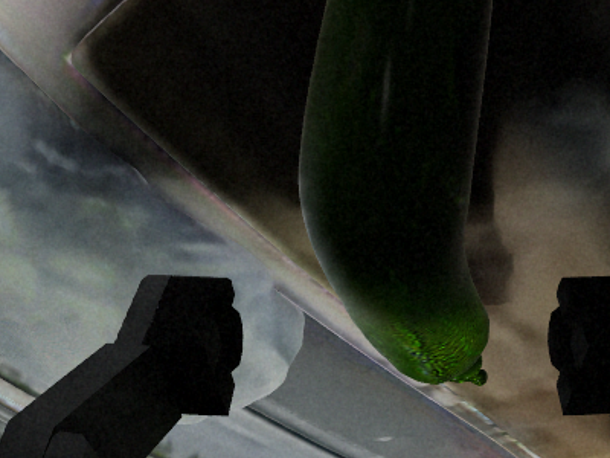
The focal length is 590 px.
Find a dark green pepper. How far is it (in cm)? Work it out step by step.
Pixel: (392, 254)
Opposite edges: (309, 82), (483, 86)
Size in pixels = sqrt((483 - 309)**2 + (86 - 82)**2) = 174 px
Physical size ~ 3.1 cm
Depth = focal length * physical size / size in pixels = 590 * 3.1 / 174 = 10.5 cm
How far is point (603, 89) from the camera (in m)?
0.126
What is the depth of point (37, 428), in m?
0.065
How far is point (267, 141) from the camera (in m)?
0.145
